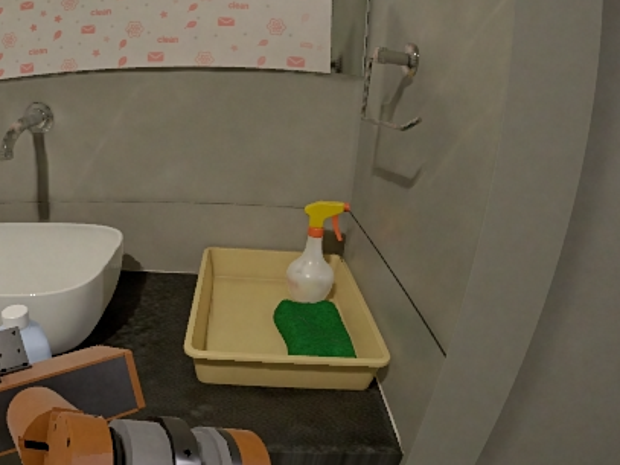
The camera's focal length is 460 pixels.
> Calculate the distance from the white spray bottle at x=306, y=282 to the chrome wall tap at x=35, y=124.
about 24.8 inches
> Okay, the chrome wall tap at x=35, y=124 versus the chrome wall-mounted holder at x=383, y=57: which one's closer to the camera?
the chrome wall-mounted holder
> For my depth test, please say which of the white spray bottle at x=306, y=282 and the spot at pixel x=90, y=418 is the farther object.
the white spray bottle at x=306, y=282
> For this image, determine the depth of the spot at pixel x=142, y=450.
about 6.0 inches
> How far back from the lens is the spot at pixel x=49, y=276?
about 32.8 inches
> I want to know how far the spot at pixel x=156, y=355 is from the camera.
about 26.7 inches
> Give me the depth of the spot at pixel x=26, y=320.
about 17.8 inches
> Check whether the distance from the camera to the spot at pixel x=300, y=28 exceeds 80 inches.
no
